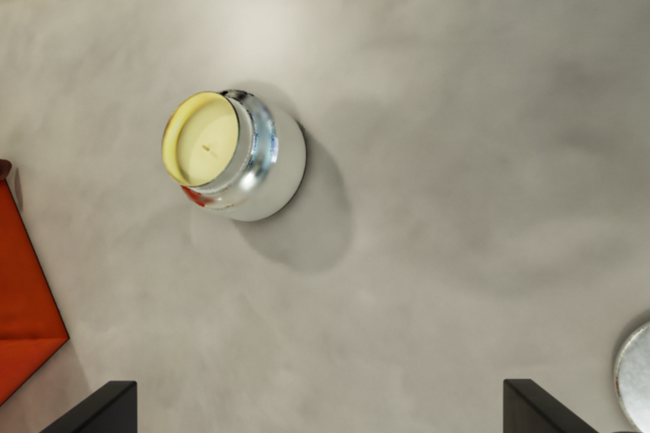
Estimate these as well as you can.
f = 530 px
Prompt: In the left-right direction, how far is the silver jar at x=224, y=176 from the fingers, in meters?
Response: left by 0.061

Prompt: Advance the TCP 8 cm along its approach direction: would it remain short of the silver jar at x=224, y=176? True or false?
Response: true

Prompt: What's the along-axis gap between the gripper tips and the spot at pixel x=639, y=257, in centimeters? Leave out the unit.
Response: 11.7

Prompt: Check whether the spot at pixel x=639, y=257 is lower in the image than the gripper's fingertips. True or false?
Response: false

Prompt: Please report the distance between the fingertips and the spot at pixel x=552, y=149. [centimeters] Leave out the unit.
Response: 20.4

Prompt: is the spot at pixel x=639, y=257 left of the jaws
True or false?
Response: false

